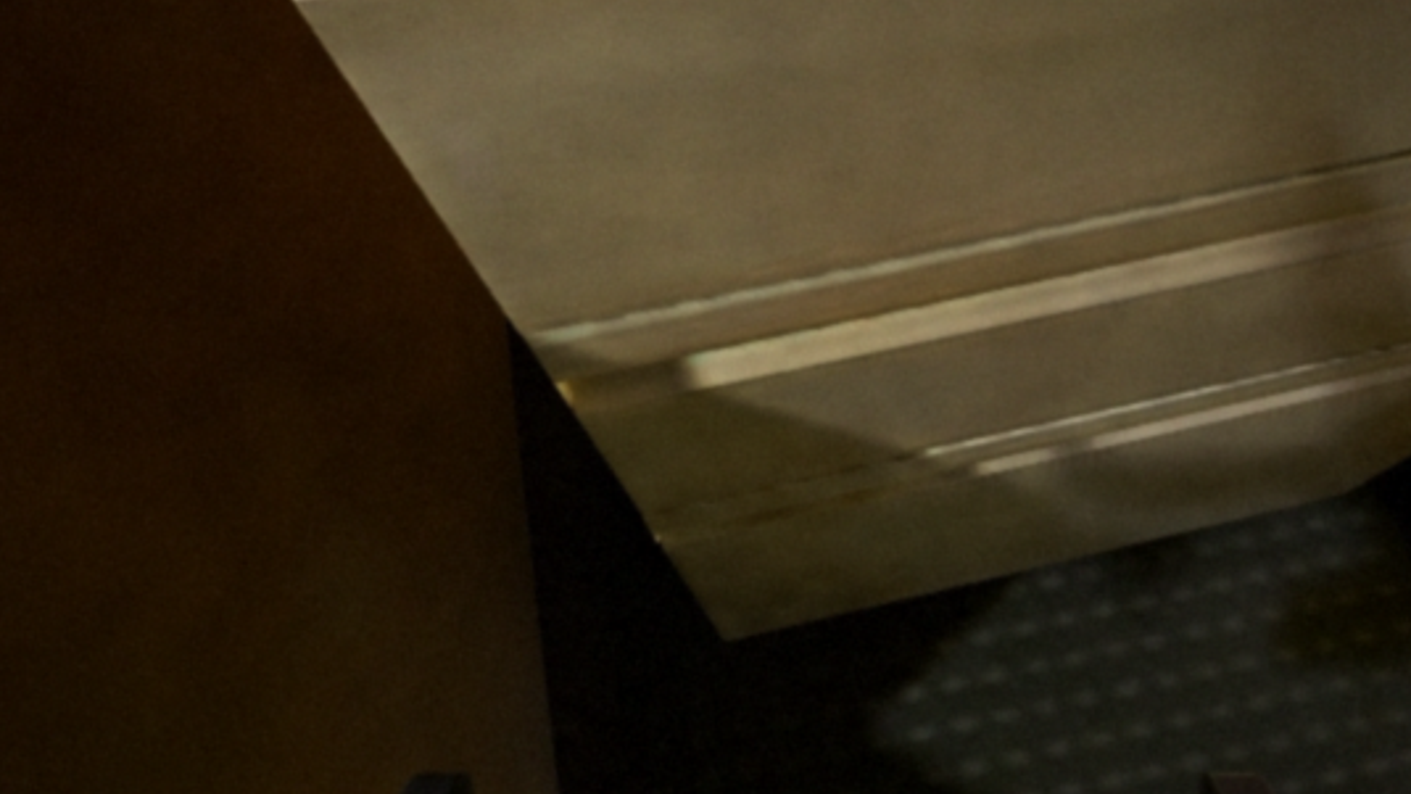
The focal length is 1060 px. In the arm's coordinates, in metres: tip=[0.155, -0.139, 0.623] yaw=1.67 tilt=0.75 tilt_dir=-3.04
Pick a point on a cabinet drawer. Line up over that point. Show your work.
Cabinet drawer: pixel (1391, 415)
Going straight down, the gripper lands at: (823, 792)
Gap right in the picture ≈ 0.246 m
Gap up in the picture ≈ 0.147 m
Picture right, in the arm's axes = (cos(yaw), sin(yaw)) = (cos(1.67), sin(1.67)) = (-0.099, 0.995)
Picture up, in the arm's axes = (-sin(yaw), cos(yaw)) = (-0.995, -0.099)
Move = gap right × picture right + gap up × picture up = 0.246 × (-0.099, 0.995) + 0.147 × (-0.995, -0.099) = (-0.171, 0.230) m
Goal = tip + move = (0.155, -0.139) + (-0.171, 0.230) = (-0.016, 0.091) m
Distance to move = √((-0.171)² + 0.230²) = 0.287 m
Lined up before the move (within 0.02 m)? 0.287 ≥ 0.02, so no
